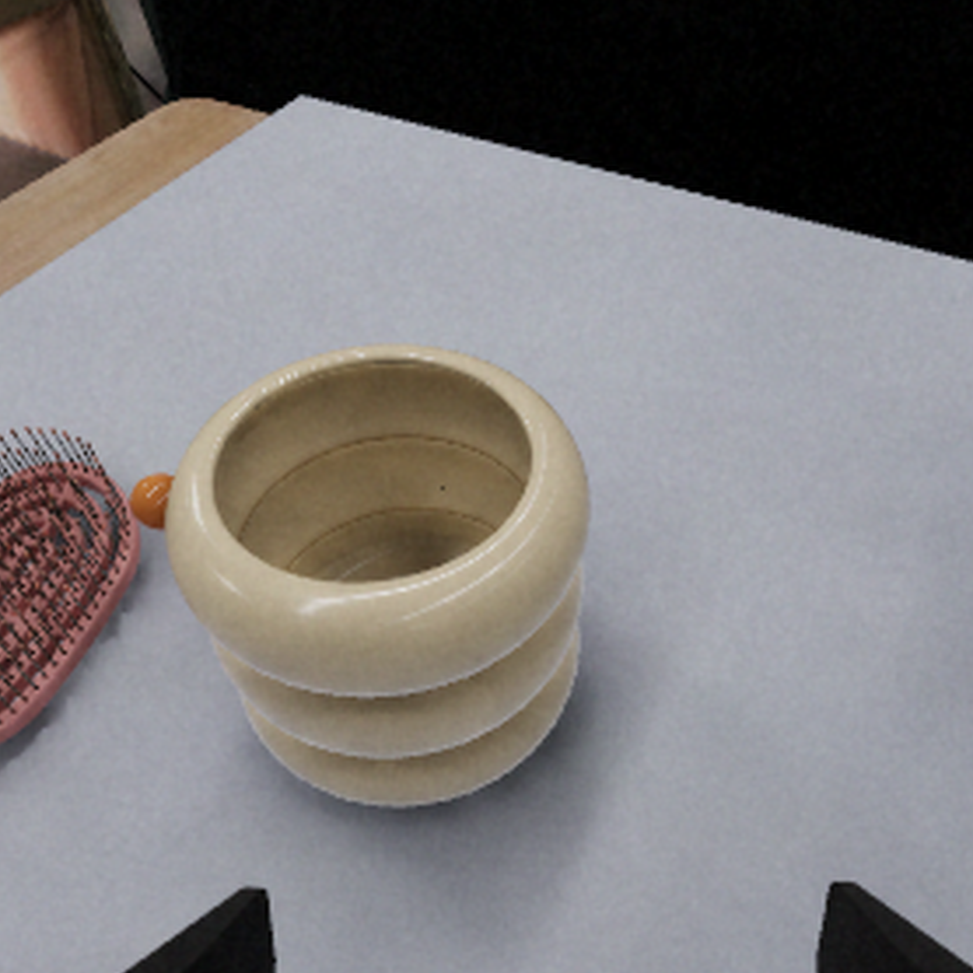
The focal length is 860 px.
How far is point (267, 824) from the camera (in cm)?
24.8
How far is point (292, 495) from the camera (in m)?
0.261
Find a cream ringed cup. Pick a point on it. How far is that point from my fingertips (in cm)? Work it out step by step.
Where the fingertips would meet: pixel (546, 924), depth ≈ 10.7 cm
Cream ringed cup: pixel (432, 481), depth ≈ 27.8 cm
Forward = object depth - fingertip depth = 27.8 - 10.7 = 17.1 cm
Right of the fingertips ≈ -3.7 cm
Down from the fingertips ≈ -7.2 cm
Straight-line distance = √(forward² + right² + down²) = √(17.1² + (-3.7)² + (-7.2)²) = 18.9 cm
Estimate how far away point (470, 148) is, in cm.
49.7
